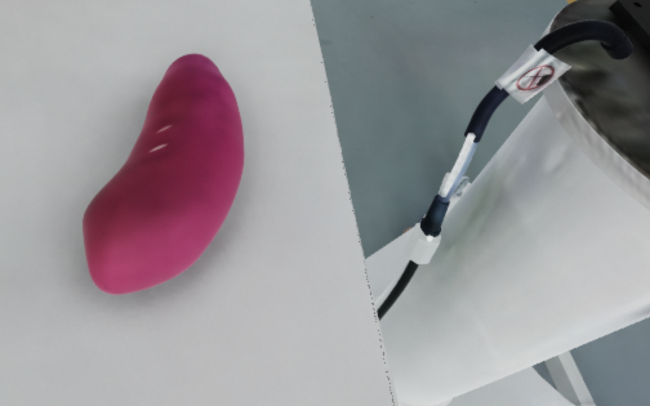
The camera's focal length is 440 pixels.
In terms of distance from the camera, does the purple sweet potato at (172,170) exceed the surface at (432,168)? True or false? false
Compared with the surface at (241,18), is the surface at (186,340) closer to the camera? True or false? true
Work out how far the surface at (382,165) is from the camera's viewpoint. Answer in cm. around 116.8 cm
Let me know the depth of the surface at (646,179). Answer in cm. around 24.2 cm
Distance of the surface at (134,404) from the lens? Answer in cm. around 14.6 cm
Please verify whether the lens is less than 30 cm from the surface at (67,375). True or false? true
